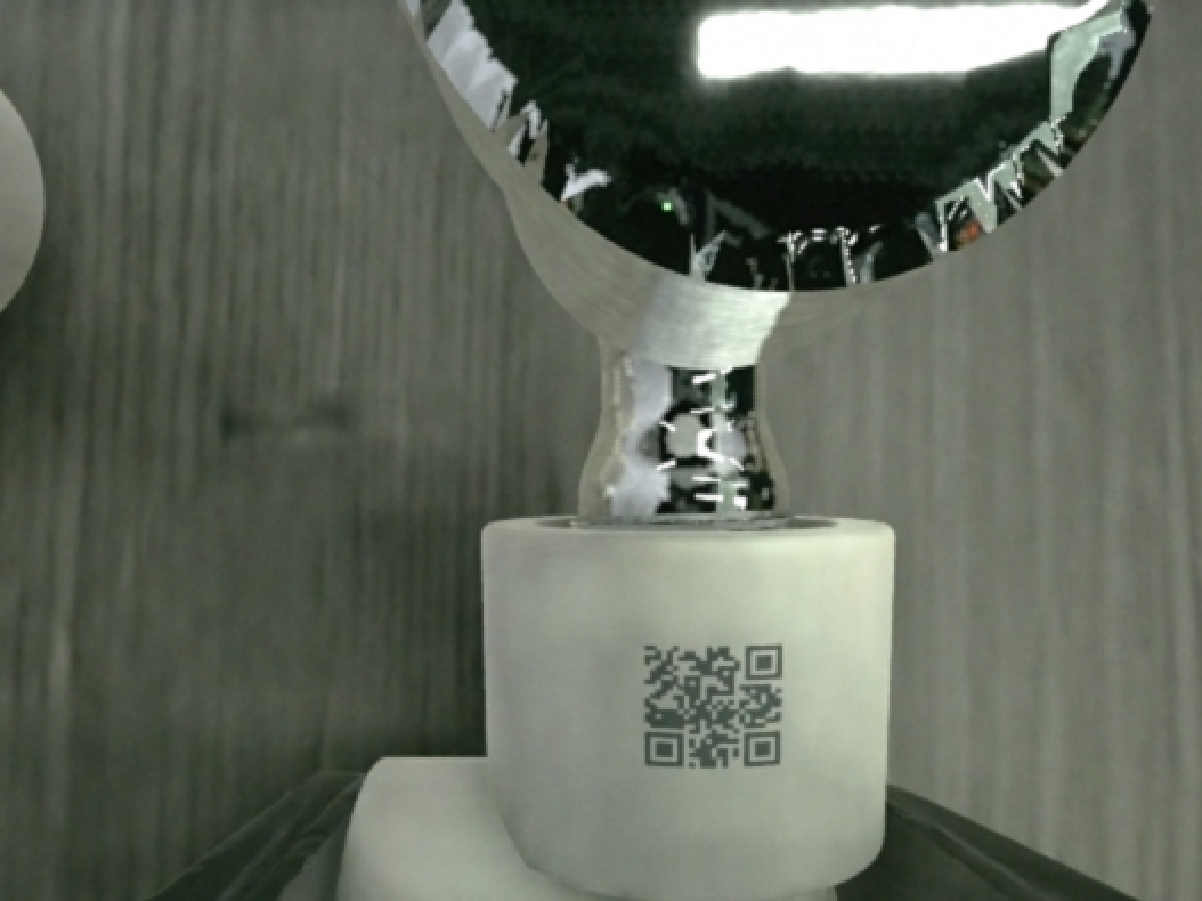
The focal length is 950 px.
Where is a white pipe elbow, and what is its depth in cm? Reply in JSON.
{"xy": [639, 842], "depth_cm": 7.3}
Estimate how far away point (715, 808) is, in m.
0.072
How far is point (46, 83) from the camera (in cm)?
12.4
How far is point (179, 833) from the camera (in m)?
0.120
